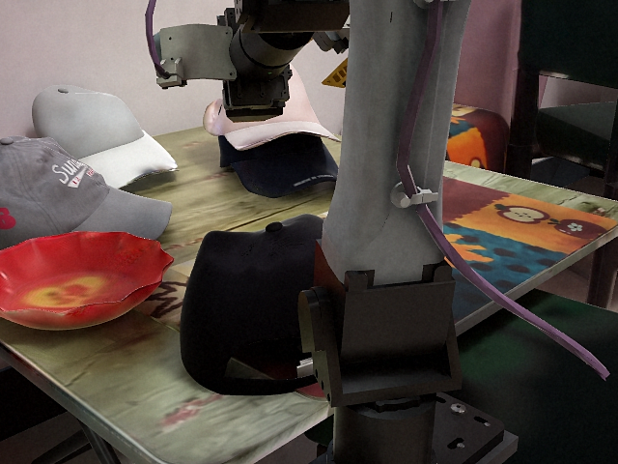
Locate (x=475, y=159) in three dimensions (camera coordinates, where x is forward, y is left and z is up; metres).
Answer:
(1.726, -0.379, 0.166)

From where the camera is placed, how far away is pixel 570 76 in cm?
158.8

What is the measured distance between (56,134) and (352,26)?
0.804 metres

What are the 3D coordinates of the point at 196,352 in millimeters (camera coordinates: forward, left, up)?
(615, 92, -99)

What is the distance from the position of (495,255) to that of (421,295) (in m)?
0.477

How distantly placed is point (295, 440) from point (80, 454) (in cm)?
37.4

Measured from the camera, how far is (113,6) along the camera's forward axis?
49.63 inches

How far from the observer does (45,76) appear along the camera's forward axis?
120.7 cm

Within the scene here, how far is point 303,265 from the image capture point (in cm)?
60.1

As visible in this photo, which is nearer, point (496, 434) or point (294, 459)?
point (496, 434)

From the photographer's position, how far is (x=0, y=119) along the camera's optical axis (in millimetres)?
1171

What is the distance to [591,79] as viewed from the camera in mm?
1534

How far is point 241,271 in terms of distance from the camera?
2.016ft

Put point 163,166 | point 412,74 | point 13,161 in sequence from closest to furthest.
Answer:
point 412,74 < point 13,161 < point 163,166

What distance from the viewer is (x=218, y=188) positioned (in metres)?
1.103

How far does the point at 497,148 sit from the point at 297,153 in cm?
82.4

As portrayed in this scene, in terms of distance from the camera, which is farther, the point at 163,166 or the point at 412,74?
the point at 163,166
